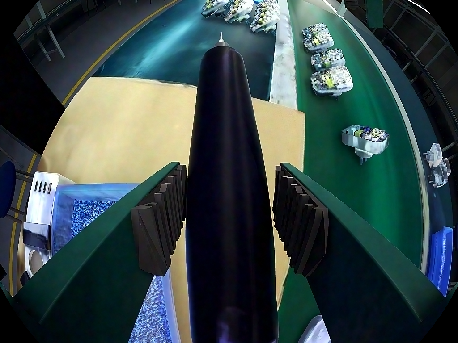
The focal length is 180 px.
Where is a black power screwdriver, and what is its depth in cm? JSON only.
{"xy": [239, 306], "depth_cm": 4.8}
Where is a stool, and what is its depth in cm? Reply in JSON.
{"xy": [31, 180], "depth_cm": 52.1}
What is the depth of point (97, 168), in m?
0.194
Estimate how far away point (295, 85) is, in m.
0.292
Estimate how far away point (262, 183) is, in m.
0.071
